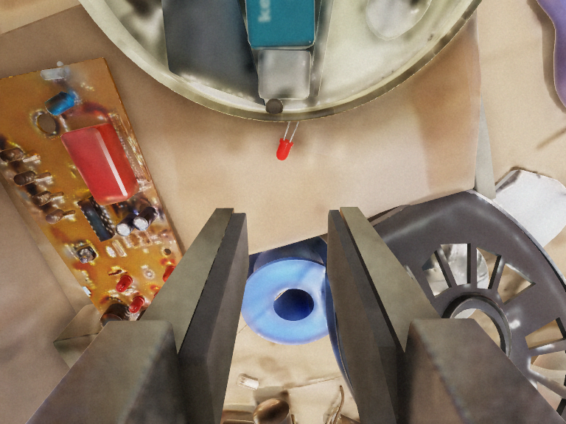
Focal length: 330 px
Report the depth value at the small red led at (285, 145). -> around 127 millimeters
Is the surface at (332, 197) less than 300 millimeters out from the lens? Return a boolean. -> true
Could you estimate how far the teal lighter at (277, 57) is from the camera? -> around 107 millimeters
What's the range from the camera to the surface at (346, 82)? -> around 120 millimeters
